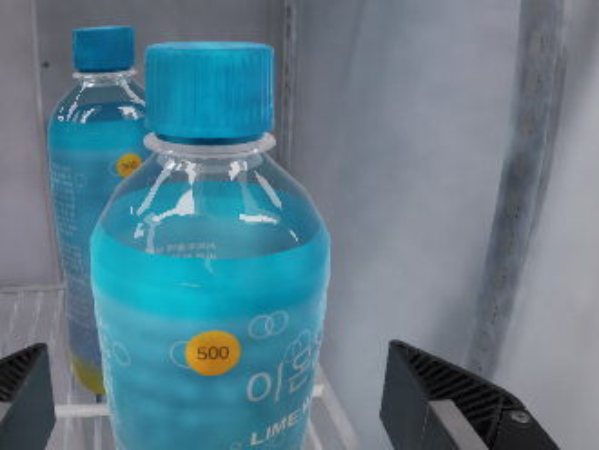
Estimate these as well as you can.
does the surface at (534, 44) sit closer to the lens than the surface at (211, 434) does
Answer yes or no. no
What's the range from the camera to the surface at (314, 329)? The surface at (314, 329) sits about 148 mm away.
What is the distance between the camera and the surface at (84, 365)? 308 mm.
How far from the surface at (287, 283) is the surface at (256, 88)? Approximately 44 mm.
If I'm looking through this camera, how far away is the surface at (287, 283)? Roughly 131 mm from the viewpoint.
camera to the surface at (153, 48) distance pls That's 127 mm.
